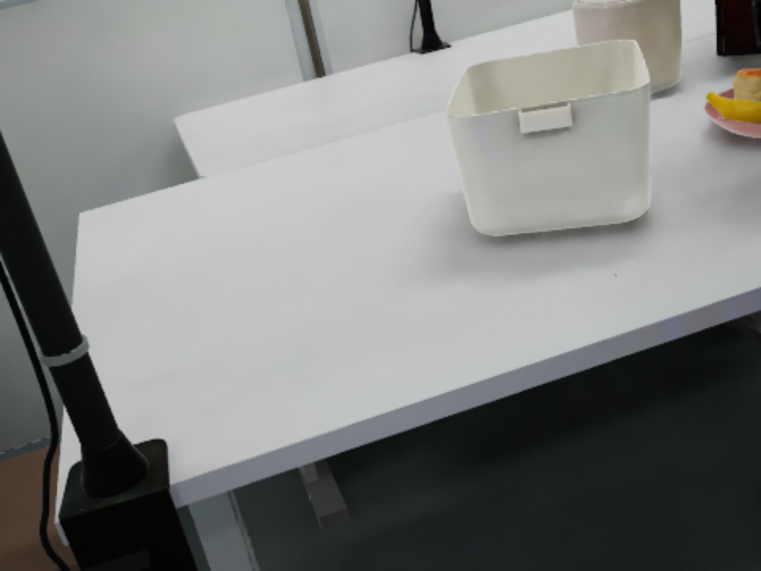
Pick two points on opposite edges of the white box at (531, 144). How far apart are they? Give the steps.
True span ≈ 17.8 cm
Opposite edges: (455, 157), (650, 126)
Apparent span = √((650 − 455)² + (157 − 126)²) = 197 px
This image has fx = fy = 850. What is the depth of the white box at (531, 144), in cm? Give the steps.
Depth = focal length × true span ÷ apparent span = 850 × 17.8 ÷ 197 = 76.8 cm
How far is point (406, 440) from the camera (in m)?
1.896
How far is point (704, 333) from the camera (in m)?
2.023
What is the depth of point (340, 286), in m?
0.841
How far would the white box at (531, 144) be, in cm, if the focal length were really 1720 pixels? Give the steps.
Depth = focal length × true span ÷ apparent span = 1720 × 17.8 ÷ 197 = 155.4 cm
